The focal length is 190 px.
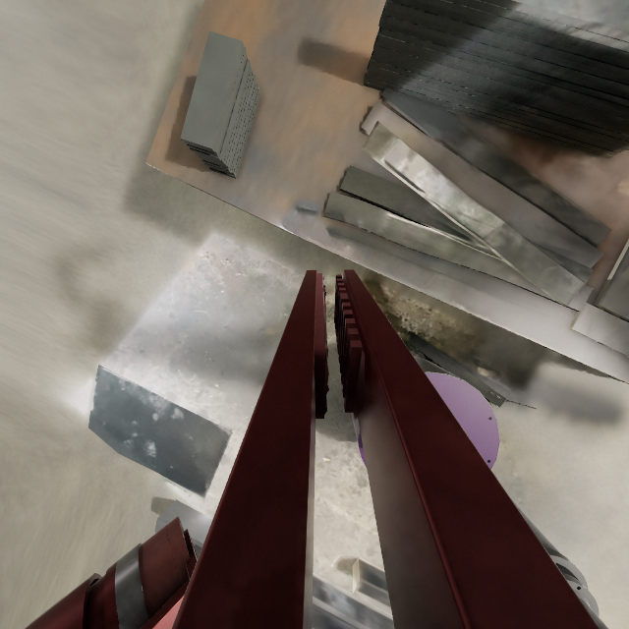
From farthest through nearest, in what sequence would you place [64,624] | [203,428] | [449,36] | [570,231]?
[203,428] > [570,231] > [449,36] > [64,624]

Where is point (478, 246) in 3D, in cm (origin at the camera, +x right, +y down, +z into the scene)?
(31.7, -13.2, 37.2)

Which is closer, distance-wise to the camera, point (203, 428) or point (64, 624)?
point (64, 624)

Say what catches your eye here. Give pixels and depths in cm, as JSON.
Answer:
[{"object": "flat grey strip", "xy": [376, 193], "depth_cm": 38.0}, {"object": "dark rectangular mat", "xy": [146, 438], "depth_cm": 120.2}]

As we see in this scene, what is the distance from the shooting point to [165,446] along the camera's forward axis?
119.7 centimetres

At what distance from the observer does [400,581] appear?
0.83 inches

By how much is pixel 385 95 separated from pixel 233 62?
0.903 feet

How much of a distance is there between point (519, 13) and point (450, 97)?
4.20 inches

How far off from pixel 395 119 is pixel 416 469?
54.2 centimetres

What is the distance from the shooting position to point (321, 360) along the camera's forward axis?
3.5 cm

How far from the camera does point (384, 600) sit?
105.5 cm

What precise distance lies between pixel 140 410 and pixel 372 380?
169.7 cm

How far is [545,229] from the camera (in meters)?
0.367

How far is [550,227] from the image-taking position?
36.5 cm

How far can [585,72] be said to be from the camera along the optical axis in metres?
0.275

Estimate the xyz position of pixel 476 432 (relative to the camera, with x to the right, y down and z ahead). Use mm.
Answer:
(647, 474, 769)

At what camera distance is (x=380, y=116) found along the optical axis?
37.0 cm

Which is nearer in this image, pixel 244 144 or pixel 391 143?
pixel 391 143
